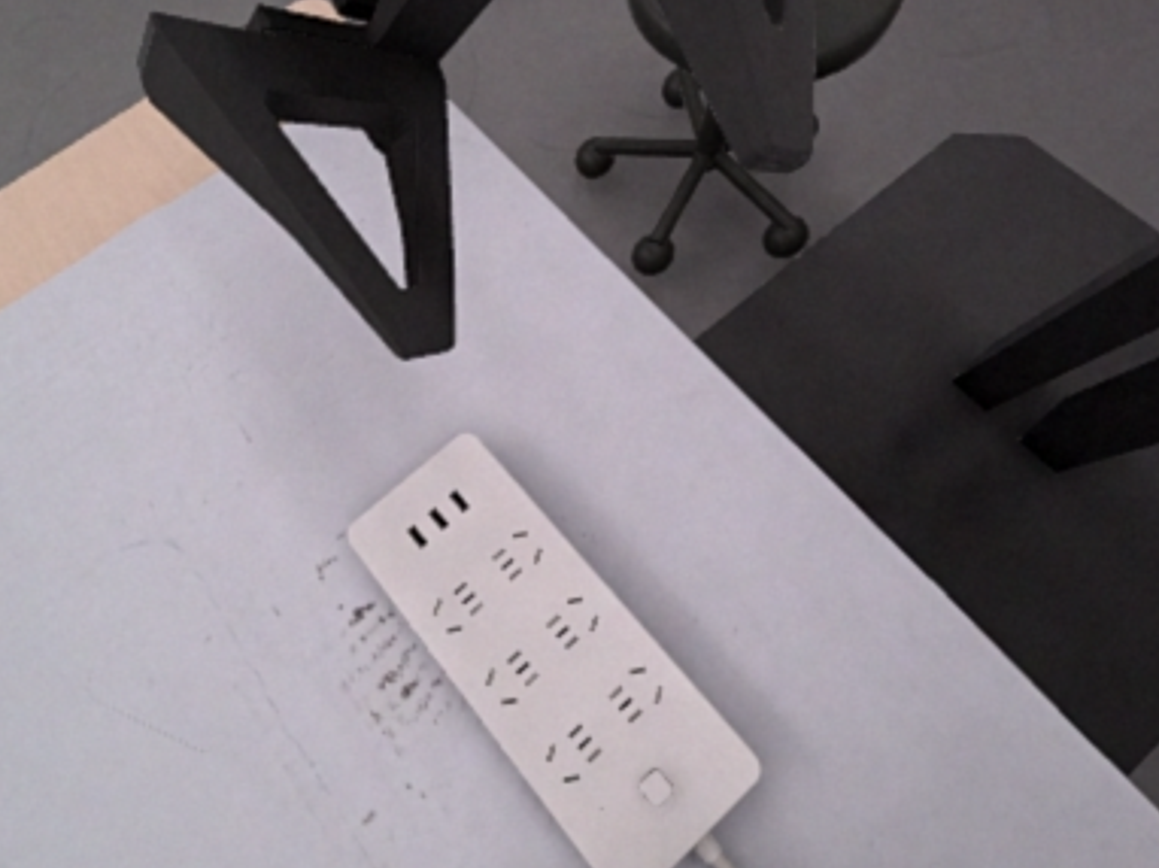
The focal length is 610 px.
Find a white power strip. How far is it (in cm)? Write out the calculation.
Location: (656, 742)
Endpoints: (407, 478), (713, 861)
Apparent size = √((713 - 407)² + (861 - 478)²) = 490 px
Real size ≈ 22.7 cm
Distance = focal length · real size / apparent size = 610 · 22.7 / 490 = 28.3 cm
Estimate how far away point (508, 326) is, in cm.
37.5
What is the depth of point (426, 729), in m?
0.311
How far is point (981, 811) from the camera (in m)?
0.282
